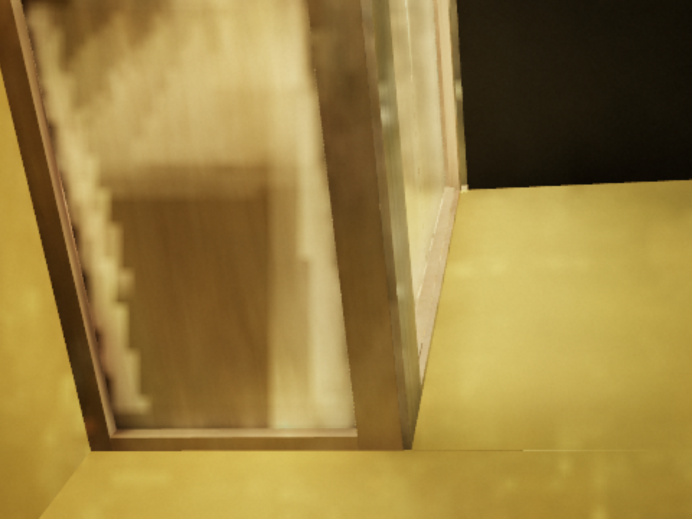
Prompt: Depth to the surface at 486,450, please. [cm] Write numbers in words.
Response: One hundred four centimetres.

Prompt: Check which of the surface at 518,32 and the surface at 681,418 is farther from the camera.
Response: The surface at 518,32.

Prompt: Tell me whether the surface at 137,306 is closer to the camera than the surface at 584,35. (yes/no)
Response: Yes.

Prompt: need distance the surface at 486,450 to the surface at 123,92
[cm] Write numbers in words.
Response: Fifty-five centimetres.

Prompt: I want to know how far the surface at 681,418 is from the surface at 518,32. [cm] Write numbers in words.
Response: One hundred one centimetres.

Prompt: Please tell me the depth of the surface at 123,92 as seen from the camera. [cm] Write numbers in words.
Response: Ninety-eight centimetres.

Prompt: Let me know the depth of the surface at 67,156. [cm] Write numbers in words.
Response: One hundred one centimetres.

